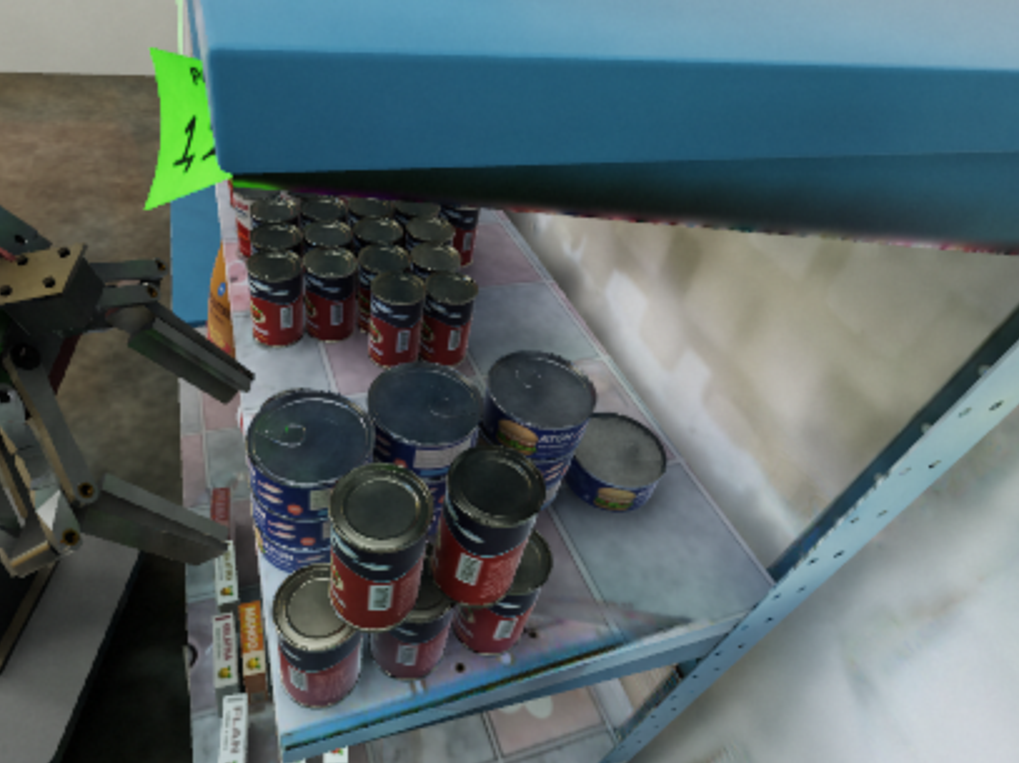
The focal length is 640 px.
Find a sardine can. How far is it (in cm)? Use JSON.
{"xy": [266, 301], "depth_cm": 63.2}
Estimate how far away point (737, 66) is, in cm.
16.0
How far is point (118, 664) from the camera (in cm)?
96.5
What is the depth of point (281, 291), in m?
0.626
